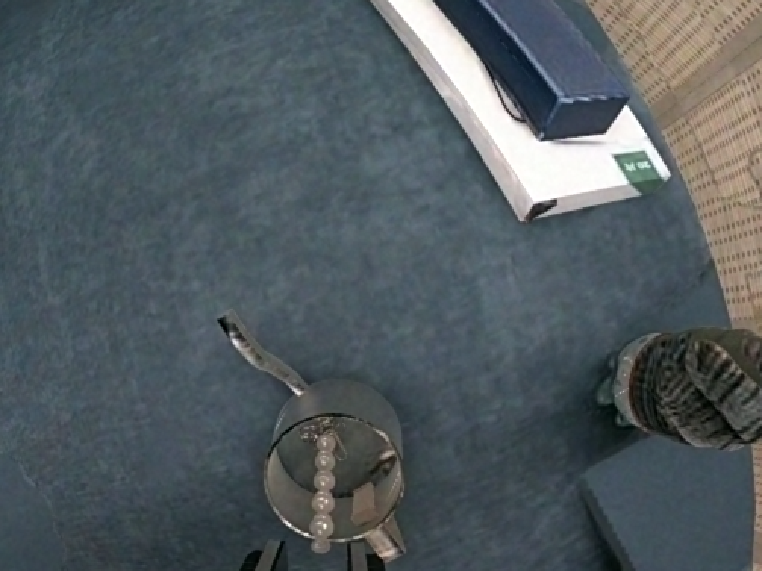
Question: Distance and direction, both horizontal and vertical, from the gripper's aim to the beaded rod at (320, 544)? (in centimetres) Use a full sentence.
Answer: To line the gripper up with the beaded rod at (320, 544), it should move 0.1 cm right and 0.2 cm up.

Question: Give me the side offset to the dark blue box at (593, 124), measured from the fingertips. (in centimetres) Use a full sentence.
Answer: The left-right offset of the dark blue box at (593, 124) with respect to the end effector is 17.5 cm right.

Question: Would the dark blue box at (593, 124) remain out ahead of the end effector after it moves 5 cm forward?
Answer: Yes

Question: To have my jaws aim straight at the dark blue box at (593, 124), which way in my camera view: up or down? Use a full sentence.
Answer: To point right at the dark blue box at (593, 124), the image-frame shift for the gripper is up.

